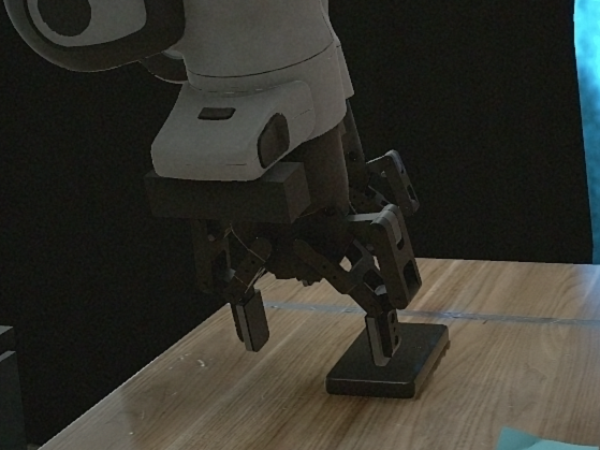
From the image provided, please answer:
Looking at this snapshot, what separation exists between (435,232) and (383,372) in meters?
1.62

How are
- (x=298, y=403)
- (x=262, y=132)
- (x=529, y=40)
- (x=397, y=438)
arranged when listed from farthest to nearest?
(x=529, y=40), (x=298, y=403), (x=397, y=438), (x=262, y=132)

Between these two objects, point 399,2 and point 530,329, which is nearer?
point 530,329

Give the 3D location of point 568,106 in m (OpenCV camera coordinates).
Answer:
(0.548, -0.241, 2.592)

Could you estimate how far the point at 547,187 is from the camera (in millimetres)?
2644

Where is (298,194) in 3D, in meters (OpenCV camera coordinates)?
(-0.001, -0.016, 0.694)

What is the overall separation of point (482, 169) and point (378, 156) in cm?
22.4

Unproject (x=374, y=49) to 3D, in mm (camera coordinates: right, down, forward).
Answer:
(156, -368, 2672)

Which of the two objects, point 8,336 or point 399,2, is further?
point 399,2

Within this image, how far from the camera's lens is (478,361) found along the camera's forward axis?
121.7cm

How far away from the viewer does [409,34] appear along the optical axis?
8.743ft

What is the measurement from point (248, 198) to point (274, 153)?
0.03 metres

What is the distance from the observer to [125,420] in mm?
1125

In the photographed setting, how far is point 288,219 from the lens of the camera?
68.7 centimetres

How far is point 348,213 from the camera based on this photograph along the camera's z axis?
77.1 cm

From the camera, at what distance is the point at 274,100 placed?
2.277 feet

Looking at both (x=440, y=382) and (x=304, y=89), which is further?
(x=440, y=382)

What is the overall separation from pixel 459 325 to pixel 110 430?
0.40 metres

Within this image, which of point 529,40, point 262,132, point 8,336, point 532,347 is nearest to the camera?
point 262,132

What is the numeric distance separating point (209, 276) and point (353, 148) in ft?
1.17

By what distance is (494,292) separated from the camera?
1.43 m

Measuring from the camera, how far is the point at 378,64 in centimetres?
267.8

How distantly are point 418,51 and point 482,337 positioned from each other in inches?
57.82
